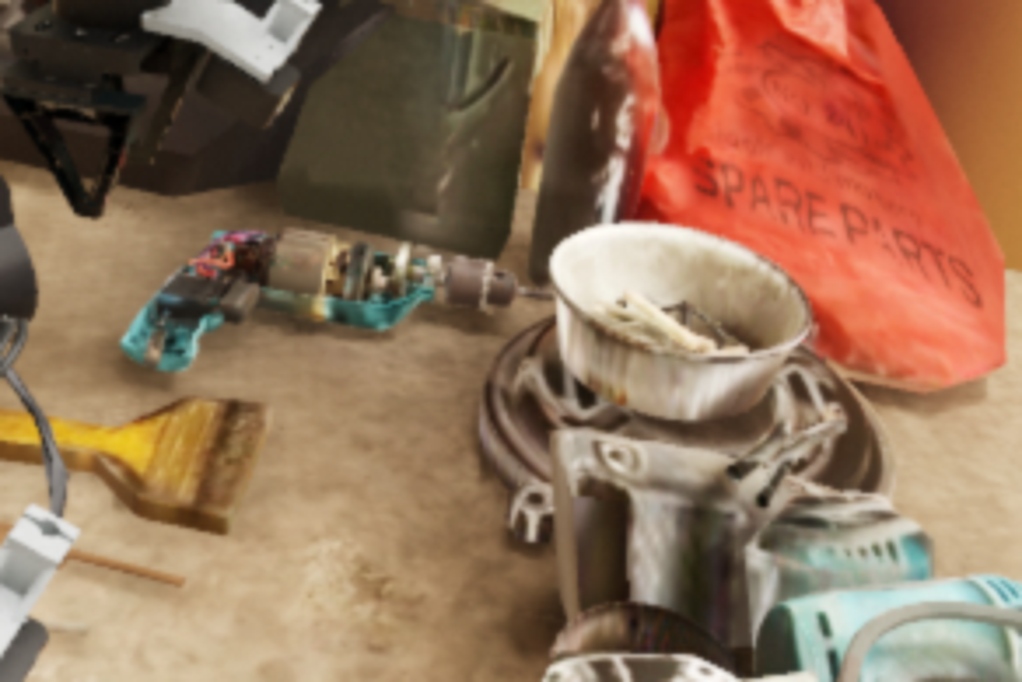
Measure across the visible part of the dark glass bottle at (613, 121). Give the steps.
Real size ≈ 7.4 cm
Endpoints: (549, 110), (654, 128)
Size in the image = √((654 - 549)² + (128 - 110)²) = 107 px
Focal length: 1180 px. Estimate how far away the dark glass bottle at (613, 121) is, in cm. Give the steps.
Depth = focal length × real size / size in the image = 1180 × 7.4 / 107 = 81.6 cm
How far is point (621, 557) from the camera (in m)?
0.55
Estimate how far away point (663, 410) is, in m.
0.69
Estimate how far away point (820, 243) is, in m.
0.84
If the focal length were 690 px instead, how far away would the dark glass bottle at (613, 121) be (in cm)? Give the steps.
Depth = focal length × real size / size in the image = 690 × 7.4 / 107 = 47.7 cm
